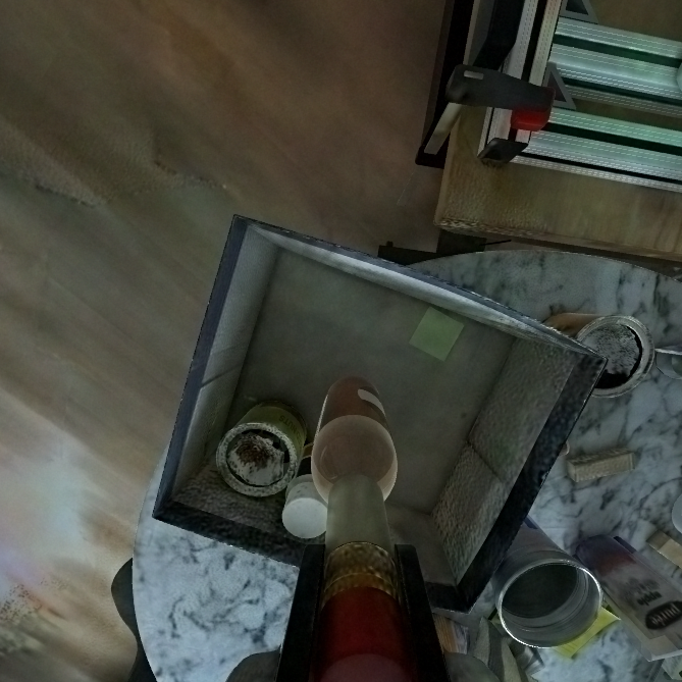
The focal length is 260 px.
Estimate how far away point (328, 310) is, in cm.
31.0
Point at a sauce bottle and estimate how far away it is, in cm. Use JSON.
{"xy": [356, 440], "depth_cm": 13.0}
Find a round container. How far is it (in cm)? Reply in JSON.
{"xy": [559, 591], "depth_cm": 27.0}
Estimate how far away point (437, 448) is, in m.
0.341
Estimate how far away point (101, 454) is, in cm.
114.8
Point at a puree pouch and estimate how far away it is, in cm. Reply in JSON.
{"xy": [620, 571], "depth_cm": 32.7}
